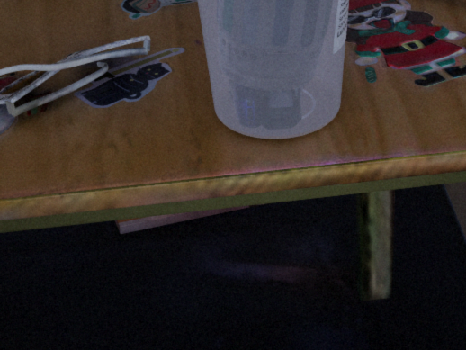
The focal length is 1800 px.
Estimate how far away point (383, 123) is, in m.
1.211
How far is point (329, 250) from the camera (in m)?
2.003
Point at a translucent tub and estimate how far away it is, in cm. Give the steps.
Pixel: (281, 43)
Edge pixels: (199, 15), (346, 31)
Apparent span = sqrt((346 - 199)^2 + (31 - 15)^2) = 148 px
Real span ≈ 9.7 cm
Distance from the camera = focal length * real span / apparent span = 1800 * 9.7 / 148 = 118.0 cm
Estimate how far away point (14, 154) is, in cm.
119.2
